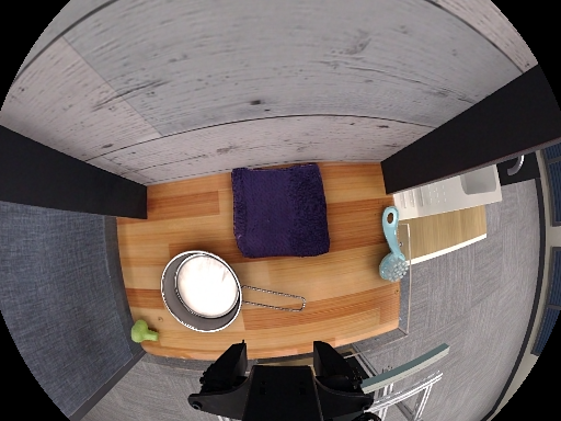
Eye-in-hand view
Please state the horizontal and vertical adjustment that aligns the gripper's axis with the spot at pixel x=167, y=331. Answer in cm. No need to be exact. left: 16, then down: 5
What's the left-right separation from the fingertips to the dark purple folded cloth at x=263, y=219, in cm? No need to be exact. left: 2
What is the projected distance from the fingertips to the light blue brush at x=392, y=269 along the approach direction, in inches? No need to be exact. 3
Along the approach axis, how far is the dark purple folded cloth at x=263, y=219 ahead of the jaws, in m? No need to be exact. 0.09
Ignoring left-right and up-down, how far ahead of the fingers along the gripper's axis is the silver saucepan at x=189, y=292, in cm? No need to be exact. 9
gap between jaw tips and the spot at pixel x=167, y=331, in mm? 191
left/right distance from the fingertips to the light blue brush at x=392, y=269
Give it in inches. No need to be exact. right: 5
